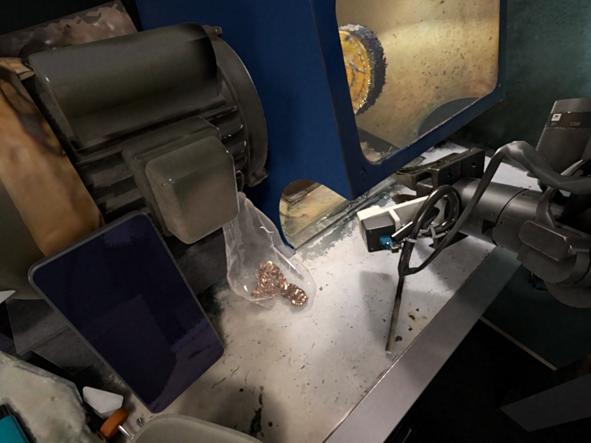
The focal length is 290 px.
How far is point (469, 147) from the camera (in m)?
0.529
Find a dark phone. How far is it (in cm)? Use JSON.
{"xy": [176, 341], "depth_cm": 24.6}
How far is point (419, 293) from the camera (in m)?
0.328
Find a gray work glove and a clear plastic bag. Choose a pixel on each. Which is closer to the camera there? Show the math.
Gray work glove: at (51, 425), depth ≈ 21.9 cm
Clear plastic bag: at (256, 241), depth ≈ 27.4 cm
Compare the depths: 21.9 < 27.4
Closer: gray work glove
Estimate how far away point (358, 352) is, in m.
0.286
